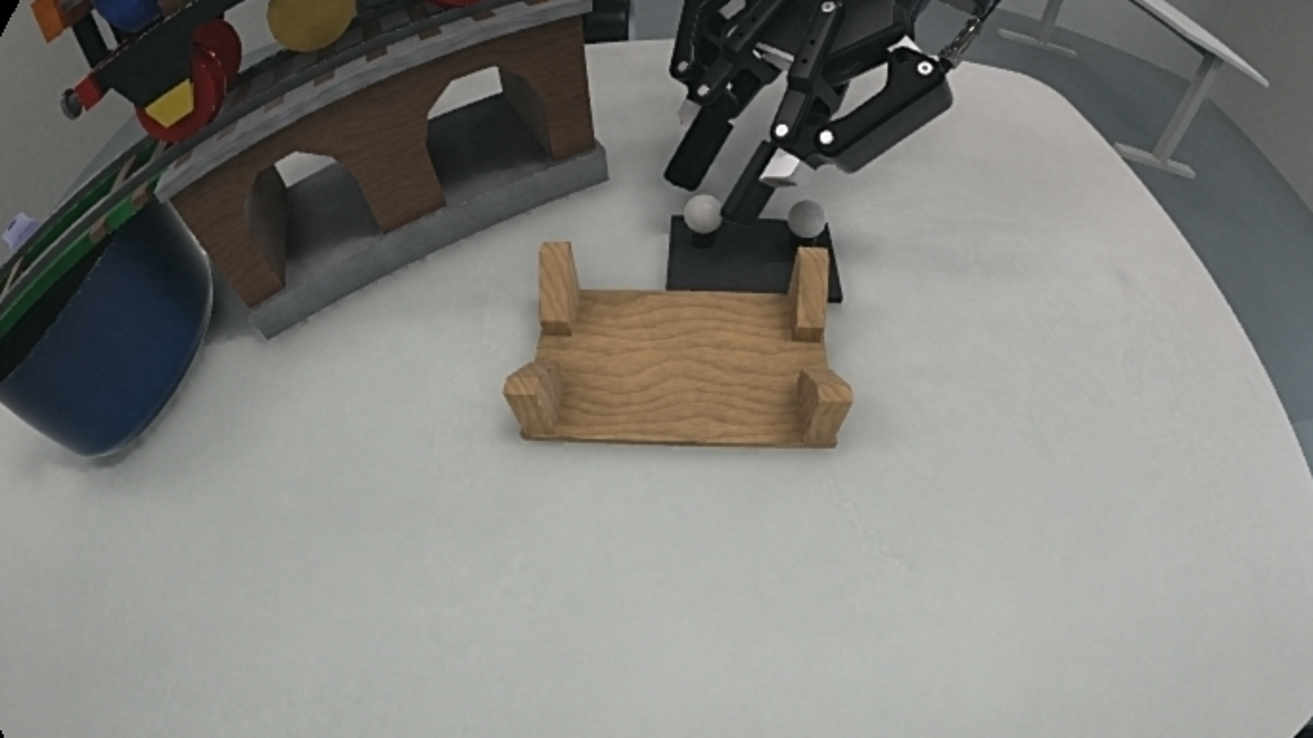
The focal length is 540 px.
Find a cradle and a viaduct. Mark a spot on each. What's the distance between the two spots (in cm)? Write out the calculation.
Cradle: at (725, 315), depth: about 22.8 cm
Viaduct: at (372, 69), depth: about 16.4 cm
Offset in the image plane: about 17.3 cm
Depth offset = 22.8 - 16.4 = 6.4 cm
Distance = sqrt(offset in the image plane^2 + depth offset^2) = sqrt(17.3^2 + 6.4^2) = 18.4 cm
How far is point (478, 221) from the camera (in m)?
0.255
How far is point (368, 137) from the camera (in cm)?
18.8
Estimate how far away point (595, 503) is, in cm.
18.8
